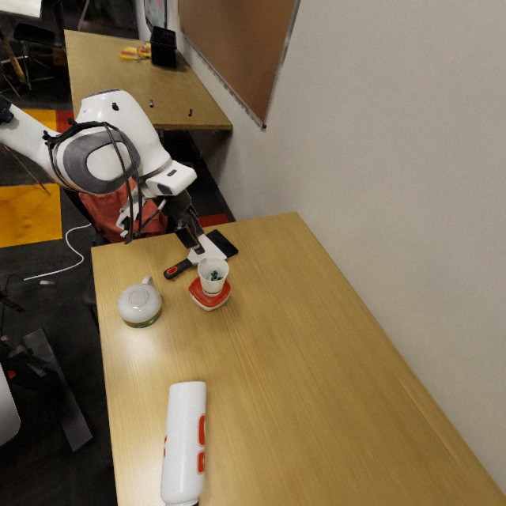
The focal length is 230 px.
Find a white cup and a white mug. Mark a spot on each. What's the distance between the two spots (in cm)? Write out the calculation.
White cup: at (204, 269), depth ≈ 69.9 cm
White mug: at (133, 302), depth ≈ 64.7 cm
Offset in the image plane ≈ 20.9 cm
Depth offset = 69.9 - 64.7 = 5.2 cm
Total distance = √(offset in the image plane² + depth offset²) = √(20.9² + 5.2²) = 21.5 cm
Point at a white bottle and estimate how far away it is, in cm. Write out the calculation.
Position in the image: (181, 471)
Opposite edges: (164, 443), (204, 443)
Size in pixels = 204 - 164 = 40 px
Actual size ≈ 8.7 cm
Distance = focal length × actual size / size in pixels = 230 × 8.7 / 40 = 50.0 cm
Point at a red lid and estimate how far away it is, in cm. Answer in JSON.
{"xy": [226, 288], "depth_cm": 74.6}
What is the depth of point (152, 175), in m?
0.436
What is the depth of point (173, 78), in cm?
183.3
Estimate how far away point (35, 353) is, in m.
1.109
